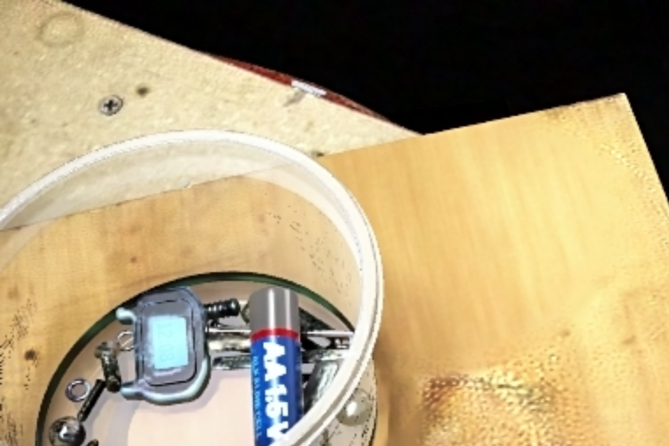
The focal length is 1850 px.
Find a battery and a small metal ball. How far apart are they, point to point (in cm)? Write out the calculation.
Battery: at (285, 401), depth ≈ 50.2 cm
Small metal ball: at (60, 436), depth ≈ 52.1 cm
Offset across the image ≈ 6.6 cm
Depth offset = 52.1 - 50.2 = 1.9 cm
Total distance = √(offset across the image² + depth offset²) = √(6.6² + 1.9²) = 6.9 cm
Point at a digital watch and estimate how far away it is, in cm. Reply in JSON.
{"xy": [160, 373], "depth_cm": 52.5}
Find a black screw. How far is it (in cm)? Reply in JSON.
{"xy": [216, 313], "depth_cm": 54.0}
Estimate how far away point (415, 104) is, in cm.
181.1
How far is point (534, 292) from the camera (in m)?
0.54
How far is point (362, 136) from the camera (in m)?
0.61
